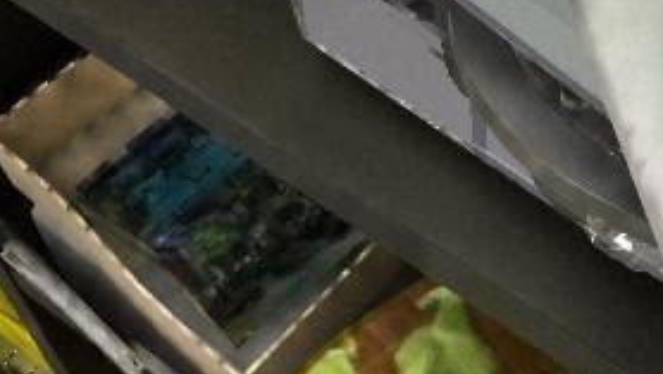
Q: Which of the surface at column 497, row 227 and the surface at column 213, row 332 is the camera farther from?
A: the surface at column 213, row 332
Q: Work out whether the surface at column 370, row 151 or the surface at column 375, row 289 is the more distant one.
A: the surface at column 375, row 289
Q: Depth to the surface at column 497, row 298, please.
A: about 559 millimetres
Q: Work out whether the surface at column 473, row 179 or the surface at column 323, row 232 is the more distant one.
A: the surface at column 323, row 232
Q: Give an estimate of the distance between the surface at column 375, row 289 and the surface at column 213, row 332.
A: about 83 millimetres
